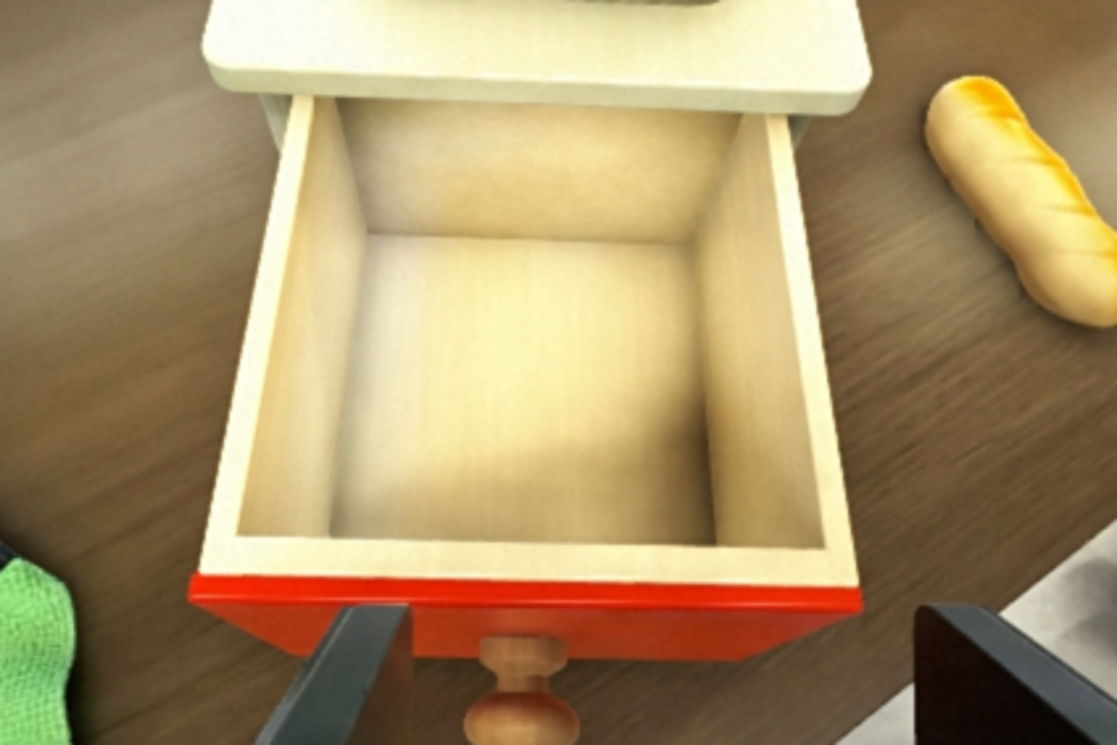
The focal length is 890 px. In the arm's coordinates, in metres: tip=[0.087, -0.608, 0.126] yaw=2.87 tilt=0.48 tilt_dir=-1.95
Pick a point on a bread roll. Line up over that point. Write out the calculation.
Bread roll: pixel (983, 151)
Going straight down, the gripper lands at: (566, 729)
Offset right in the image: about 0.144 m
Offset up in the image: about 0.173 m
Image right, in the arm's axes = (cos(yaw), sin(yaw)) = (cos(2.87), sin(2.87)) = (-0.963, 0.268)
Image up, in the arm's axes = (-sin(yaw), cos(yaw)) = (-0.268, -0.963)
Move = offset right * image right + offset up * image up = 0.144 * (-0.963, 0.268) + 0.173 * (-0.268, -0.963) = (-0.185, -0.128) m
Target = tip + move = (0.087, -0.608) + (-0.185, -0.128) = (-0.098, -0.736) m
Length of the move = sqrt((-0.185)^2 + (-0.128)^2) = 0.225 m
Lined up already (within 0.02 m)? 0.225 >= 0.02, so no
